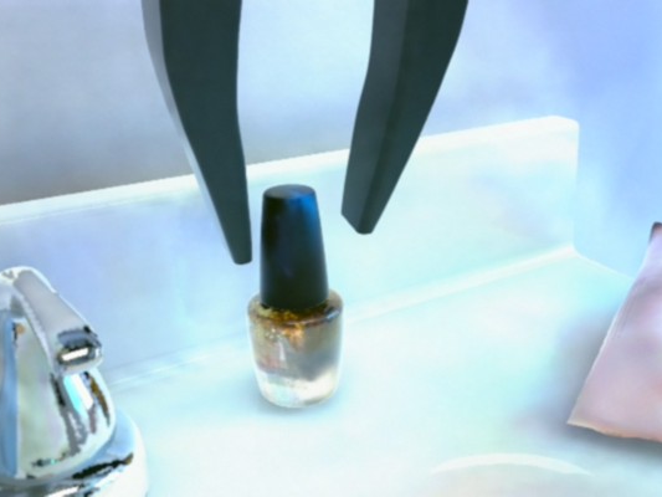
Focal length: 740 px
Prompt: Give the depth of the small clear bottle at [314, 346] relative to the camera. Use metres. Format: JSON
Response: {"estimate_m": 0.234}

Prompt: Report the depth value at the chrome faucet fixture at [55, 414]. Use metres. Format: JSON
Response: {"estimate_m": 0.184}

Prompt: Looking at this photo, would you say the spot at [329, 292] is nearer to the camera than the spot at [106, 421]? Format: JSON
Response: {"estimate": false}

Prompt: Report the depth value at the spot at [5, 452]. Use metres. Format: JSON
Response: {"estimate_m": 0.181}

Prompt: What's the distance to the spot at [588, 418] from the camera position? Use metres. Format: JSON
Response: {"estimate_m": 0.228}

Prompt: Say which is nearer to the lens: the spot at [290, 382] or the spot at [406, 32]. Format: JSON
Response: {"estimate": "spot at [406, 32]"}

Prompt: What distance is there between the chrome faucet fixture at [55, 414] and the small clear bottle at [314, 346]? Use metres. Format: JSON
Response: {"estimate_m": 0.080}

